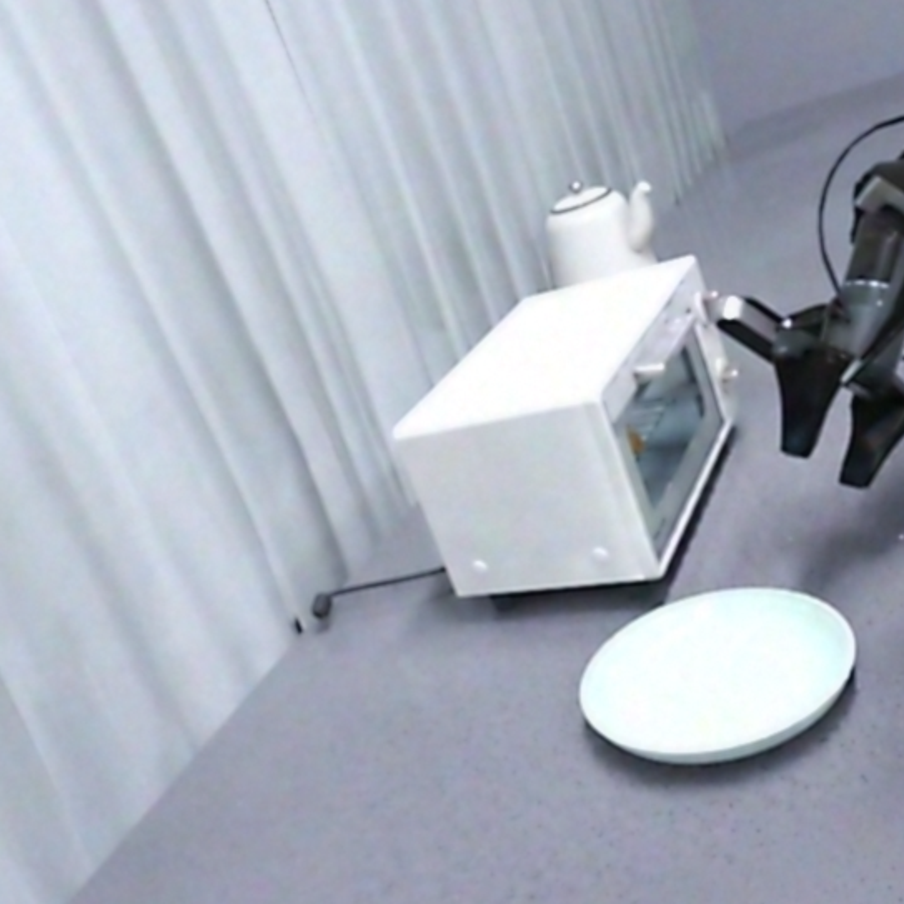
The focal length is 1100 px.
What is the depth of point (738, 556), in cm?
97.1
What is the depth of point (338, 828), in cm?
83.2
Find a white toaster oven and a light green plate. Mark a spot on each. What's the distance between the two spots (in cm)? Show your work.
White toaster oven: at (565, 491), depth ≈ 93.0 cm
Light green plate: at (783, 658), depth ≈ 80.9 cm
Offset across the image ≈ 18.2 cm
Depth offset = 93.0 - 80.9 = 12.1 cm
Straight-line distance = √(offset across the image² + depth offset²) = √(18.2² + 12.1²) = 21.9 cm
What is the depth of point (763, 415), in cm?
122.7
